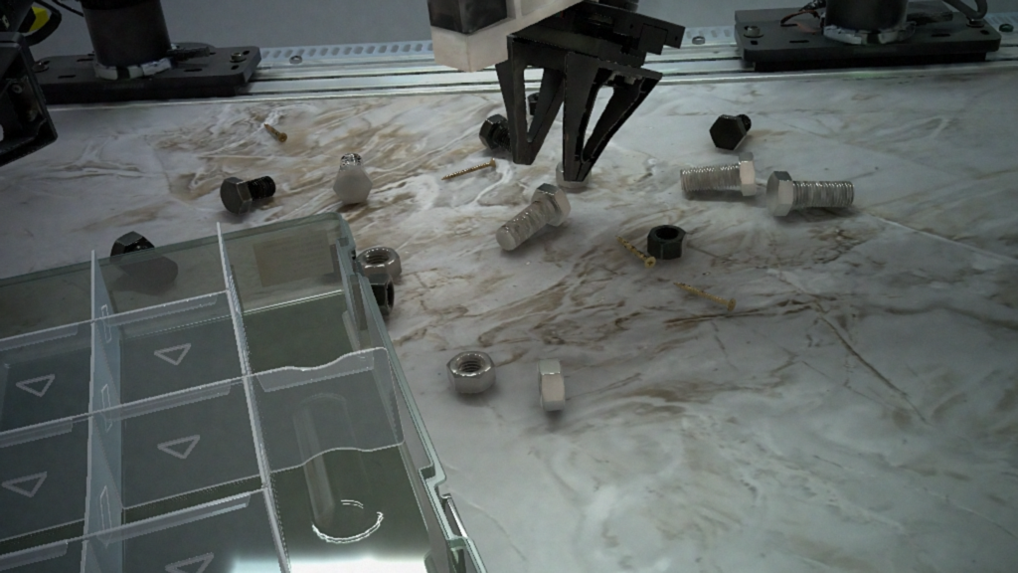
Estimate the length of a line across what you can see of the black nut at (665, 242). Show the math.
Physical size ≈ 2.3 cm
Edge pixels: (647, 242), (686, 242)
Size in the image = 686 - 647 = 39 px
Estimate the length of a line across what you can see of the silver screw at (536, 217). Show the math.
Physical size ≈ 5.1 cm
Edge pixels: (505, 249), (563, 192)
Size in the image = √((563 - 505)² + (249 - 192)²) = 81 px
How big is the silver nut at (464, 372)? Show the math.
Physical size ≈ 2.4 cm
Edge pixels: (447, 372), (496, 372)
Size in the image = 496 - 447 = 49 px
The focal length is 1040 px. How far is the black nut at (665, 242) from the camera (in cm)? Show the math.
Depth = focal length · physical size / size in the image = 1040 · 2.3 / 39 = 61.3 cm
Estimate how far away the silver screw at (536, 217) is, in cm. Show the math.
Depth = focal length · physical size / size in the image = 1040 · 5.1 / 81 = 65.5 cm
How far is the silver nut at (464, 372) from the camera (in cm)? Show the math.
Depth = focal length · physical size / size in the image = 1040 · 2.4 / 49 = 50.9 cm
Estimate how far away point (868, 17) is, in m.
0.814
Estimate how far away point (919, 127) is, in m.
0.731
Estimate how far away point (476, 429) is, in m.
0.490
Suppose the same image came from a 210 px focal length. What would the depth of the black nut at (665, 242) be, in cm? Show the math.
Depth = focal length · physical size / size in the image = 210 · 2.3 / 39 = 12.4 cm
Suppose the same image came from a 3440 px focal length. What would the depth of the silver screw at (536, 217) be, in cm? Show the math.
Depth = focal length · physical size / size in the image = 3440 · 5.1 / 81 = 216.6 cm
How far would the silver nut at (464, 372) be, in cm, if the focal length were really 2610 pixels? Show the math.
Depth = focal length · physical size / size in the image = 2610 · 2.4 / 49 = 127.8 cm
